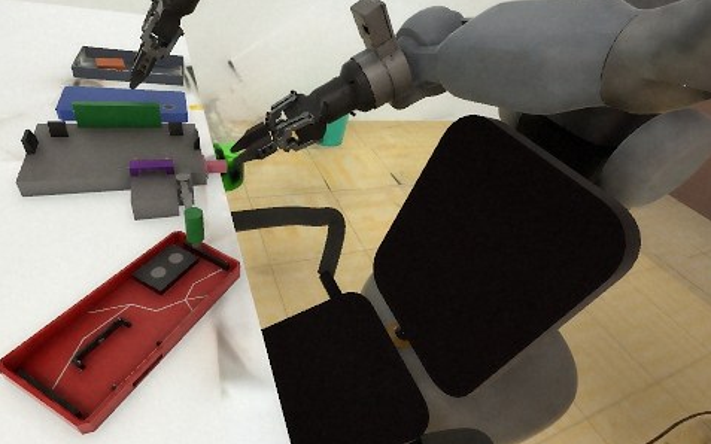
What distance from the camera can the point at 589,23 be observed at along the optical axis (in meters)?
0.288

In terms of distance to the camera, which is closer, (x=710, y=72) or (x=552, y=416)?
(x=710, y=72)

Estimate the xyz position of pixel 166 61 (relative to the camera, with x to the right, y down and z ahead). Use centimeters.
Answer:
(-38.5, -32.5, 68.5)

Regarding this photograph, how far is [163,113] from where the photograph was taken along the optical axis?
1.704 ft

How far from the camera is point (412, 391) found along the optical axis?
677 millimetres

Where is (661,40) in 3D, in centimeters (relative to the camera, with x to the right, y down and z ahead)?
(19.6, -11.7, 24.0)

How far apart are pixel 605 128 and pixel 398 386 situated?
54.3 centimetres

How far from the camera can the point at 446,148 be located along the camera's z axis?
2.110ft

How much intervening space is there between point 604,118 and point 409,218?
34.8 cm

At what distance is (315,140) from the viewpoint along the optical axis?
45.4 cm

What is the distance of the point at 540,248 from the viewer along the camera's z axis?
50.6cm

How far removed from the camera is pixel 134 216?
367 mm

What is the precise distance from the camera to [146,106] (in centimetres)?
45.5

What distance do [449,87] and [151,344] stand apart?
1.322 ft

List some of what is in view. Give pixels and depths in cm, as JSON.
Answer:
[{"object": "jig", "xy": [118, 136], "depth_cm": 44.3}, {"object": "black chair", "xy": [447, 258], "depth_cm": 64.4}, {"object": "red phone case", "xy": [136, 321], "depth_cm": 28.8}, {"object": "dark grey open box", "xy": [88, 58], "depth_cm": 62.7}]

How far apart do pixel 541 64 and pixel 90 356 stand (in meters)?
0.431

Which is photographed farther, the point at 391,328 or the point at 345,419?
the point at 391,328

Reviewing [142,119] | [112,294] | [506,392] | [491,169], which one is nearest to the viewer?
[112,294]
